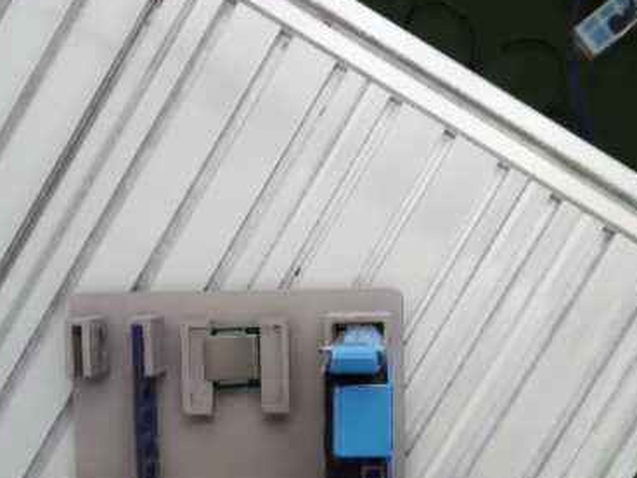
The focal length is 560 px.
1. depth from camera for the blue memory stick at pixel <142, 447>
approximately 329 mm
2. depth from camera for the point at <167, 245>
approximately 382 mm
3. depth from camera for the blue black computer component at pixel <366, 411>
approximately 196 mm
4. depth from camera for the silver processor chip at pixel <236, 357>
approximately 341 mm
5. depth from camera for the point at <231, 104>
approximately 373 mm
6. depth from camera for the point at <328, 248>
approximately 360 mm
